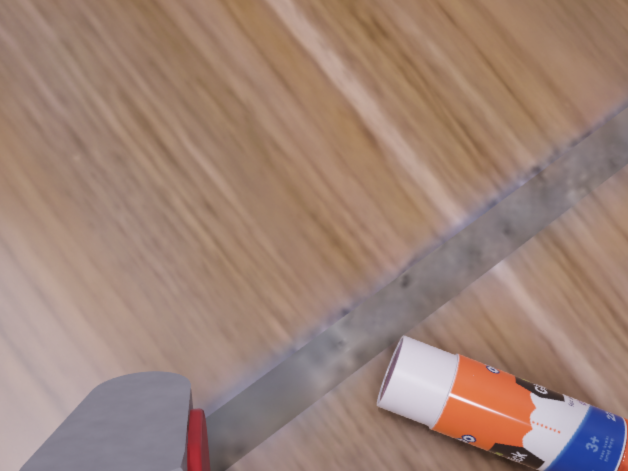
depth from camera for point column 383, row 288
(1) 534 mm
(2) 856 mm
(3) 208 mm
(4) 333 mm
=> (4)
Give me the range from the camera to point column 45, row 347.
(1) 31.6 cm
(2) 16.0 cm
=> (1)
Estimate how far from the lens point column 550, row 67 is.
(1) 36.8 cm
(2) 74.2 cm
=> (1)
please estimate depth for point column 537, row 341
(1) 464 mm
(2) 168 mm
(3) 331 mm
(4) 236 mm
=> (3)
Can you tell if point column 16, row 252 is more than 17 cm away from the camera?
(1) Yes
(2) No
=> (1)
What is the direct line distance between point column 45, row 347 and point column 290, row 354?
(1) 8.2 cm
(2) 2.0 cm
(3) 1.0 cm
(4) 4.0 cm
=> (1)
